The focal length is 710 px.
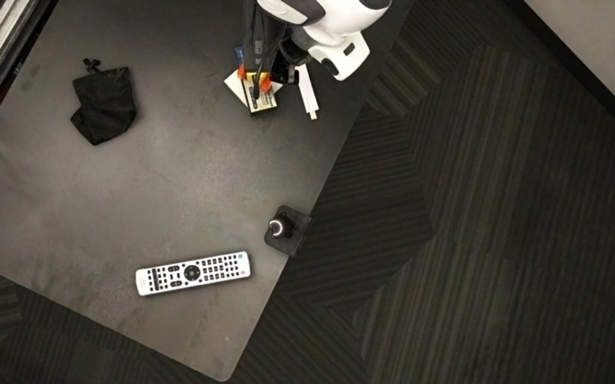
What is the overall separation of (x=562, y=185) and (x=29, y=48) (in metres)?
1.70

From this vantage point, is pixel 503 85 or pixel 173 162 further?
pixel 503 85

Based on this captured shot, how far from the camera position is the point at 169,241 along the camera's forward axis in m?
1.30

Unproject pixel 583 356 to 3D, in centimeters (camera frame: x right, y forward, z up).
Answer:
(84.7, 218.0, -50.4)

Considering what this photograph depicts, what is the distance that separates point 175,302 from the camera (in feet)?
4.23

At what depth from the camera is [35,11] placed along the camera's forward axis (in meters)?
1.36

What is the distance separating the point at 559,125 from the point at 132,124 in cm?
145.8

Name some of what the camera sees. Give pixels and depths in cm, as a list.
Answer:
- black cloth bag [101, 111]: 129.4 cm
- remote control [167, 272]: 127.2 cm
- black table clamp [295, 227]: 127.4 cm

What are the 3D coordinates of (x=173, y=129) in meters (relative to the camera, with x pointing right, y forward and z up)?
(-0.249, 1.319, 0.116)

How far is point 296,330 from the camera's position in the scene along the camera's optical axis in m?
2.13

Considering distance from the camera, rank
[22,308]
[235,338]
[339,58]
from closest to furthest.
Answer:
[339,58] < [235,338] < [22,308]

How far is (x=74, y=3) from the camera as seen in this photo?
1.33 meters

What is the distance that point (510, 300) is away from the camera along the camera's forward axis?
218.2 cm

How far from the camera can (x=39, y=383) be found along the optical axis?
6.801 feet

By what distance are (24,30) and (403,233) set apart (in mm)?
1252

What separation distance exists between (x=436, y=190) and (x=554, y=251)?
1.359 ft

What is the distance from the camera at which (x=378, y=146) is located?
7.224 ft

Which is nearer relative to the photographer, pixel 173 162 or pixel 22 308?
pixel 173 162
